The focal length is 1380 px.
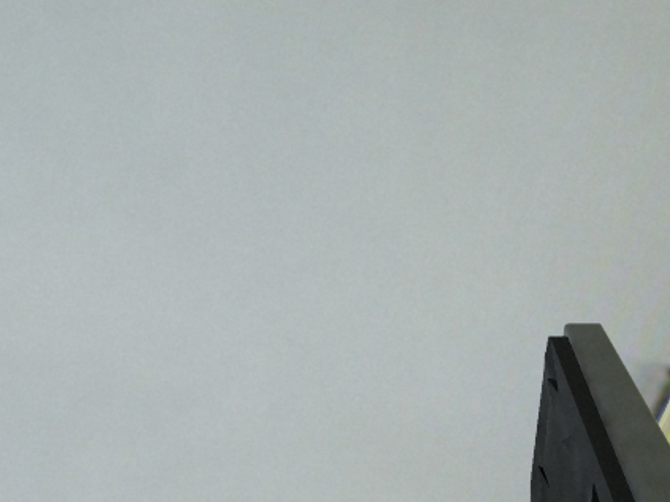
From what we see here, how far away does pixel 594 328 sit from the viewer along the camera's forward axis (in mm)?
153

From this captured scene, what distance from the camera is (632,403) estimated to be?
14.1 cm

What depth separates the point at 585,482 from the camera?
0.137 m

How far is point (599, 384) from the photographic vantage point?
0.472 feet

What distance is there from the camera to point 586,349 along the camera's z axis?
0.491 feet

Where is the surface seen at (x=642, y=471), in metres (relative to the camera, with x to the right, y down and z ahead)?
(0.028, 0.020, 0.132)

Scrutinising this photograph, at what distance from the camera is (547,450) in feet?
0.501

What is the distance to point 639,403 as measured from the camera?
0.141m

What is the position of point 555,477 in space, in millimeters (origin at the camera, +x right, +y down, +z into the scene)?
(23, 24, 149)

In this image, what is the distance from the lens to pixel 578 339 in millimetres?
151

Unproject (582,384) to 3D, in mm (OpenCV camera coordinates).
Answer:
(25, 14, 145)

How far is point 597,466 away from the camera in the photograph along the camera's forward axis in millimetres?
134
